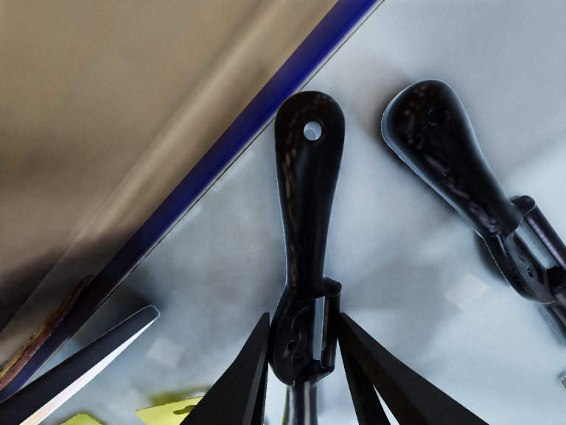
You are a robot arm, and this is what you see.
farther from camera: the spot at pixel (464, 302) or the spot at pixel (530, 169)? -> the spot at pixel (464, 302)
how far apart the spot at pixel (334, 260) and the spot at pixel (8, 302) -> 13.5 centimetres
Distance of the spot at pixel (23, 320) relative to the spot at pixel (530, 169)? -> 25.3 centimetres
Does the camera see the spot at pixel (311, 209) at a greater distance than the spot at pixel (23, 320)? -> no
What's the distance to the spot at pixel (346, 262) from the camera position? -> 9.1 centimetres
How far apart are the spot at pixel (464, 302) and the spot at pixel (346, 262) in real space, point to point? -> 7.7 centimetres
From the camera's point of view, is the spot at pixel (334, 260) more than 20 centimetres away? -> no
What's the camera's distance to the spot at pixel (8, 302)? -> 6.4 centimetres
